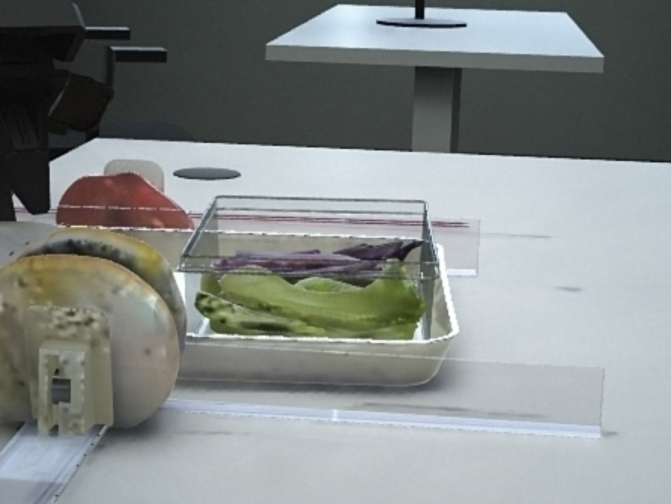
the clear plastic holder at (11, 482) camera range (metres)	0.63
real distance the spot at pixel (32, 264) to the clear plastic holder at (11, 482) (metres)	0.10
the spot at pixel (103, 408) → the spot at pixel (142, 483) length (metres)	0.07
viewer distance to the spot at pixel (103, 408) (metres)	0.70
sensor-to-spot at pixel (581, 235) distance (metres)	1.18
the spot at pixel (196, 420) depth (metres)	0.73
the spot at pixel (142, 483) observed depth (metres)	0.64
